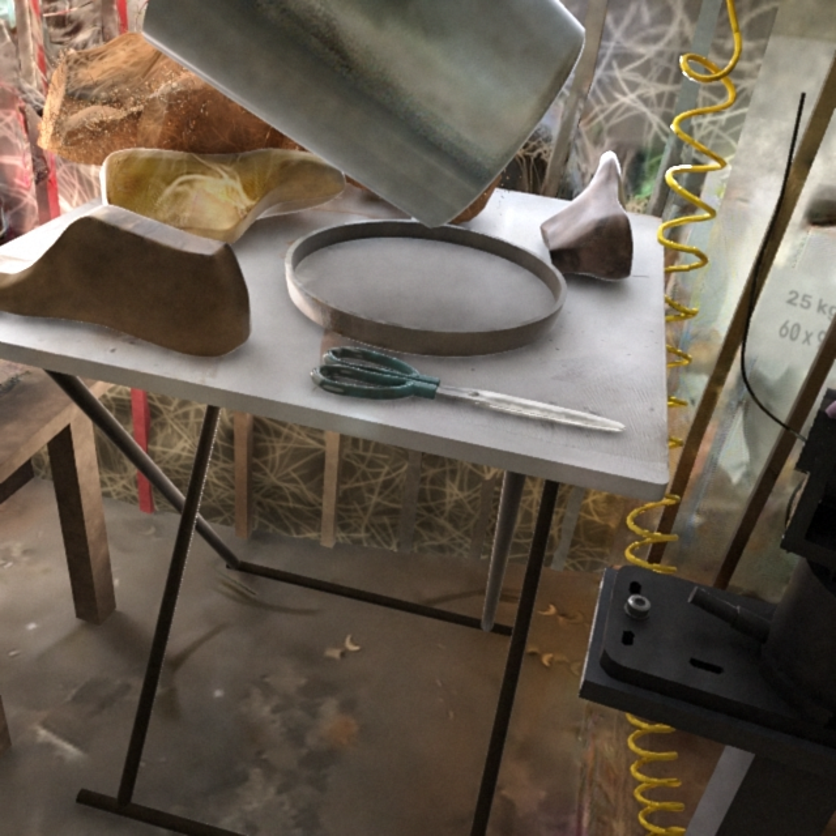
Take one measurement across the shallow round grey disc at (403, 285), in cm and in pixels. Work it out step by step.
Real span ≈ 24.1 cm
Edge pixels: (286, 271), (562, 306)
Span in the image = √((562 - 286)² + (306 - 271)²) = 278 px
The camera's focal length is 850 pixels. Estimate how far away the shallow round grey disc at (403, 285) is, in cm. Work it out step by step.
Distance from the camera = focal length × real span / span in the image = 850 × 24.1 / 278 = 73.7 cm
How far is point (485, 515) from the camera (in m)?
1.387
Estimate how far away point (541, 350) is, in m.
0.680
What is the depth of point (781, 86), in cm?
105.0
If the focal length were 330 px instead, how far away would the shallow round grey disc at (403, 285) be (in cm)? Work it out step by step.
Distance from the camera = focal length × real span / span in the image = 330 × 24.1 / 278 = 28.6 cm
